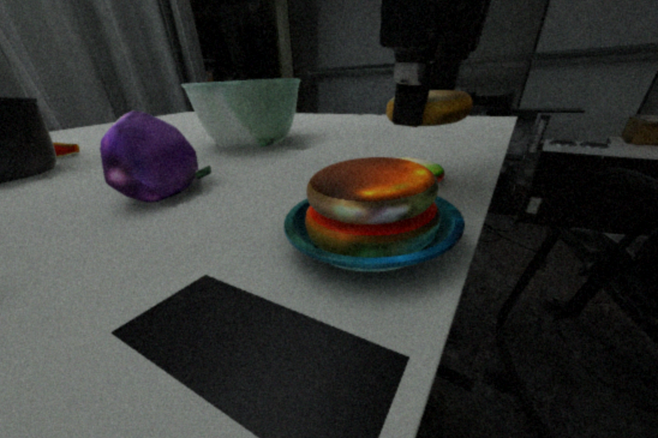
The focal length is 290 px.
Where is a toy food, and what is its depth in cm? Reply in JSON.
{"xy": [363, 201], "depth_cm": 12.4}
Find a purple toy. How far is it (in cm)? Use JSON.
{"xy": [138, 155], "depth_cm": 21.7}
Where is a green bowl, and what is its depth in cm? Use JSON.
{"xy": [238, 121], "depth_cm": 36.9}
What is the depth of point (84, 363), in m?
0.105
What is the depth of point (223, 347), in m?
0.108
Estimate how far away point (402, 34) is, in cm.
16.0
